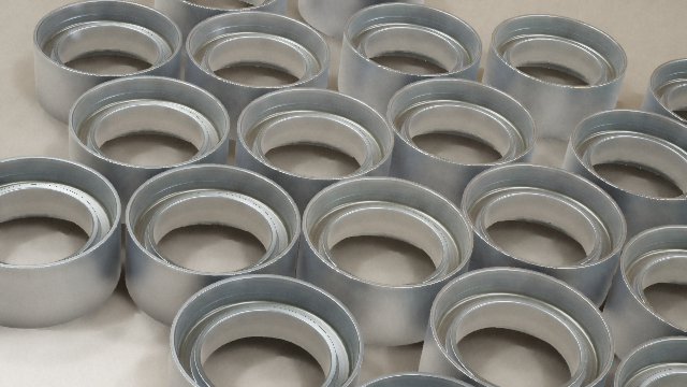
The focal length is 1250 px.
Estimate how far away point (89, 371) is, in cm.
47.3
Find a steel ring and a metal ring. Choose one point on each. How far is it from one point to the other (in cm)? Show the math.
Steel ring: pixel (529, 306), depth ≈ 49.5 cm
Metal ring: pixel (325, 331), depth ≈ 47.5 cm
Gap in the image plane ≈ 8.1 cm
Depth gap = 49.5 − 47.5 = 2.0 cm
Distance = √(gap in the image plane² + depth gap²) = √(8.1² + 2.0²) = 8.3 cm
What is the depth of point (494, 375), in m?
0.495
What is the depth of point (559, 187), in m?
0.558
